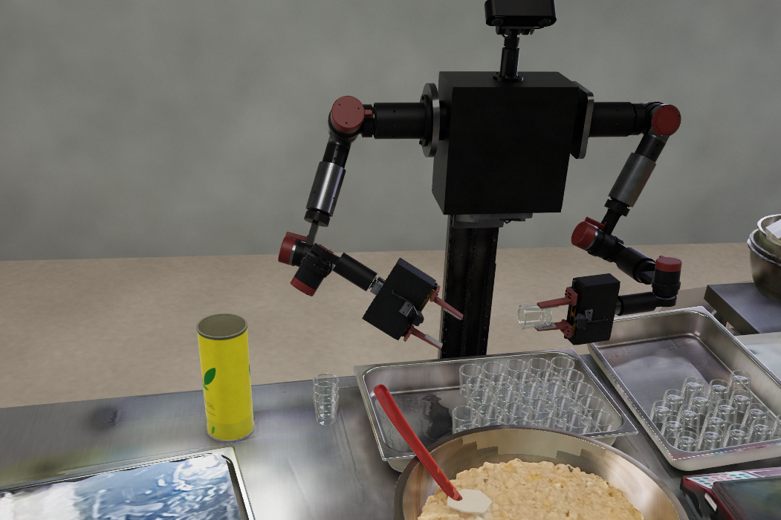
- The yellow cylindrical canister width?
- To grasp the yellow cylindrical canister, the gripper must open about 0.3 feet.
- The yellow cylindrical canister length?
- Based on the photo, the length of the yellow cylindrical canister is estimated at 0.8 feet.
